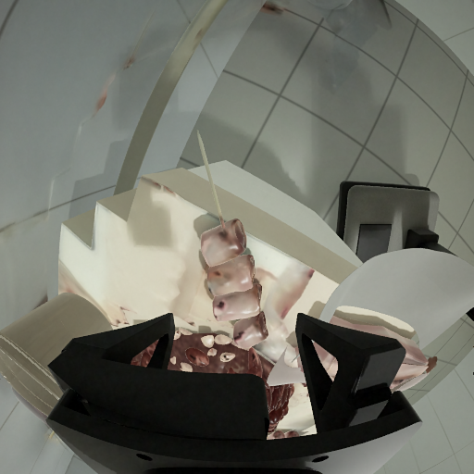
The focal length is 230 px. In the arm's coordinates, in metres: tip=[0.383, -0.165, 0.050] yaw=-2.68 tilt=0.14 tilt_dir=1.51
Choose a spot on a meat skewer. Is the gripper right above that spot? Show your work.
Meat skewer: at (225, 276)
Going straight down, the gripper lands at: (243, 250)
Gap right in the picture ≈ -0.015 m
Gap up in the picture ≈ -0.013 m
Picture right, in the arm's axes = (cos(yaw), sin(yaw)) = (cos(-2.68), sin(-2.68)) = (-0.895, -0.445)
Picture up, in the arm's axes = (-sin(yaw), cos(yaw)) = (0.445, -0.895)
Move = gap right × picture right + gap up × picture up = -0.015 × (-0.895, -0.445) + (-0.013) × (0.445, -0.895) = (0.008, 0.018) m
New position = tip + move = (0.383, -0.165) + (0.008, 0.018) = (0.391, -0.147) m
Length of the move = √(0.008² + 0.018²) = 0.01970 m
Lined up (within 0.02 m)? 0.01970 < 0.02, so yes
